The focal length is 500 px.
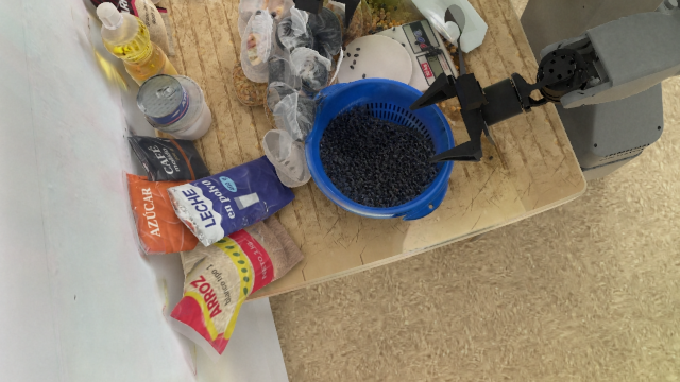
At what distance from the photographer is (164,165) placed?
35.23 inches

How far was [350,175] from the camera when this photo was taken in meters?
0.908

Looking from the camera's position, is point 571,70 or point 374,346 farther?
point 374,346

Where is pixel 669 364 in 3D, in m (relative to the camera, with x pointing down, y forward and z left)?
(0.537, 1.541, -1.019)

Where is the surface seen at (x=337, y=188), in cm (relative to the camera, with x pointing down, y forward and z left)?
(-0.5, 89.6, 0.5)

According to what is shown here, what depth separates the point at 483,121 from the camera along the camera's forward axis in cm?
72.2

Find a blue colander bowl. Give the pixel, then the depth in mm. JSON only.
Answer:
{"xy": [390, 107], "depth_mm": 959}

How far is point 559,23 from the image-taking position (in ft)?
3.344

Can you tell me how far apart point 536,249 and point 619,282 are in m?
0.276

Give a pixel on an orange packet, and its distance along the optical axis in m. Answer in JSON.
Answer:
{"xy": [159, 230], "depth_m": 0.827}

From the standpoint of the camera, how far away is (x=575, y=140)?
1432mm

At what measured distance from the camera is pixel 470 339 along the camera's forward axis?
1.603 metres

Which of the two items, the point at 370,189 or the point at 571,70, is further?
the point at 370,189

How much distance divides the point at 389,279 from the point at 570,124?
28.93 inches

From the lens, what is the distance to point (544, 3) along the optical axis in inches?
41.59

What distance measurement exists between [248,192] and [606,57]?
610 millimetres

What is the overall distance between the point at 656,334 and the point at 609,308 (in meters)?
0.154

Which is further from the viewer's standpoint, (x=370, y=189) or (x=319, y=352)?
(x=319, y=352)

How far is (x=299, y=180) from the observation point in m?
0.896
